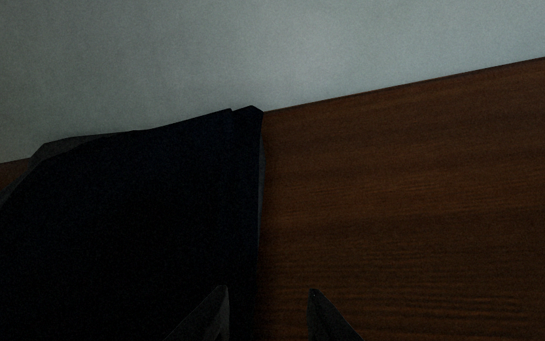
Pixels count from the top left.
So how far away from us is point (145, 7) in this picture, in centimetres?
21.8 centimetres
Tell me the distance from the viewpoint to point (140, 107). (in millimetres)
290 millimetres
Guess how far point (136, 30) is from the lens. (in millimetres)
231 millimetres
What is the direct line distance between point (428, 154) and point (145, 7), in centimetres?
25.6 centimetres
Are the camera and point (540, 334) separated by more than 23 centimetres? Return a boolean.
False
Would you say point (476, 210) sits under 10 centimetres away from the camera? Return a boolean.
False
